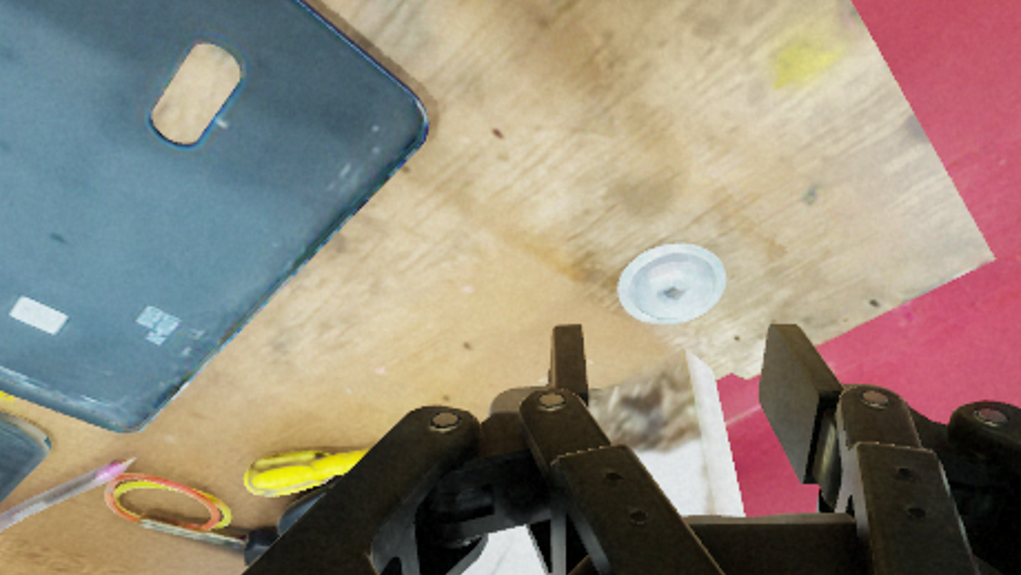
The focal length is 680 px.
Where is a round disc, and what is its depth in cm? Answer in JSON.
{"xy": [658, 280], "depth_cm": 19.0}
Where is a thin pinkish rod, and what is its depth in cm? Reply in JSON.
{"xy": [58, 496], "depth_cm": 25.6}
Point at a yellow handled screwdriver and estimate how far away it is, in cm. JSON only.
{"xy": [291, 473], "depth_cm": 24.2}
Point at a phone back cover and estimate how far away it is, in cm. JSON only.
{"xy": [125, 280], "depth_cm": 18.3}
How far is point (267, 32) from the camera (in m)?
0.136
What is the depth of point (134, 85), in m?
0.143
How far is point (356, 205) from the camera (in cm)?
16.4
